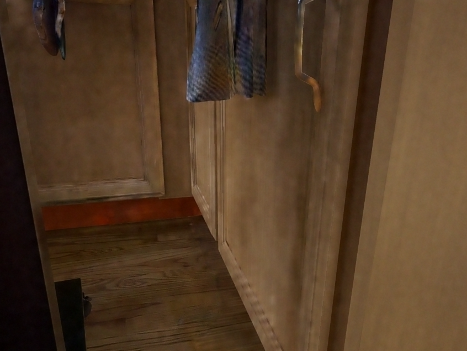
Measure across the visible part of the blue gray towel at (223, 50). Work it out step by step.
Actual size ≈ 9.5 cm
Opposite edges: (193, 50), (266, 51)
Size in the image = √((266 − 193)² + (51 − 50)²) = 73 px
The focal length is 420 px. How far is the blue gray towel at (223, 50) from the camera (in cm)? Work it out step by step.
Depth = focal length × actual size / size in the image = 420 × 9.5 / 73 = 54.7 cm
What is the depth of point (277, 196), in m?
0.563
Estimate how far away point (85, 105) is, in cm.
110.1
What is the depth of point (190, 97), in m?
0.542
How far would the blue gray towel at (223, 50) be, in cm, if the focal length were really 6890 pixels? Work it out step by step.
Depth = focal length × actual size / size in the image = 6890 × 9.5 / 73 = 896.6 cm
